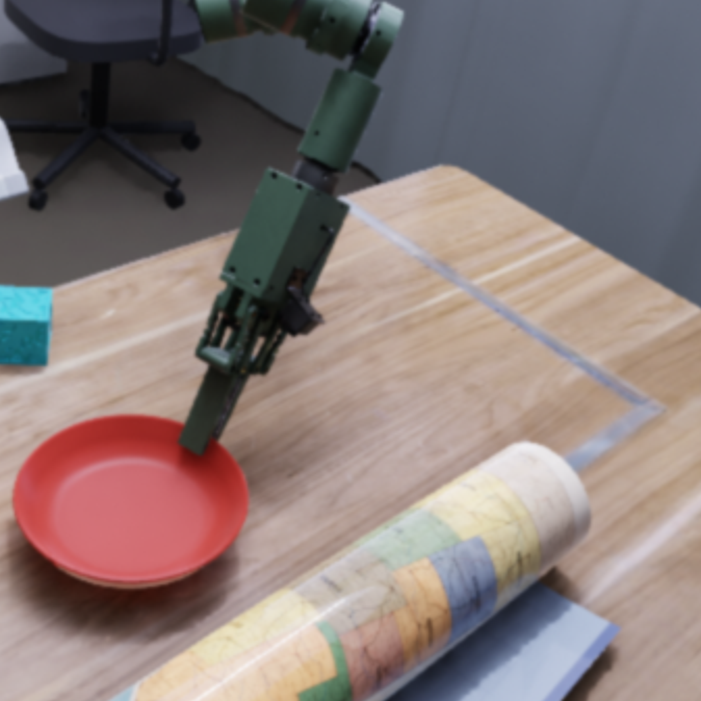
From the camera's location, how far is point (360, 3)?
790mm

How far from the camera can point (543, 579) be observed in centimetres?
85.9

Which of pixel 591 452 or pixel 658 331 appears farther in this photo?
pixel 658 331

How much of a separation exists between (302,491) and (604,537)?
254 mm

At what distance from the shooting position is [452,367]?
1061 mm

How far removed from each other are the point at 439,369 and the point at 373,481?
183 mm

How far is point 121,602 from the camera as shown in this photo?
0.770 meters

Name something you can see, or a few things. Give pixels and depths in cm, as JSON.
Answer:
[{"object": "red plate", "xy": [136, 483], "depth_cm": 84.2}, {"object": "teal block", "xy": [15, 325], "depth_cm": 92.6}]

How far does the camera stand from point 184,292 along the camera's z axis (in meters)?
1.084

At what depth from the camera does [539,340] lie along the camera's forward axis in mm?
1126

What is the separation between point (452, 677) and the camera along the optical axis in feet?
2.511

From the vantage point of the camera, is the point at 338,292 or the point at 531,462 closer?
the point at 531,462

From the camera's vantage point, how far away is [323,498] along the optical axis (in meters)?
0.886

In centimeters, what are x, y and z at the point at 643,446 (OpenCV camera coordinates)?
(27.4, 8.8, 101.4)

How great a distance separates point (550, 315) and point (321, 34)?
1.614 feet

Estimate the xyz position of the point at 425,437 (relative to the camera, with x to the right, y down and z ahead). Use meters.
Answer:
(0.067, 0.077, 0.969)

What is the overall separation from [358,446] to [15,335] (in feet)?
1.040
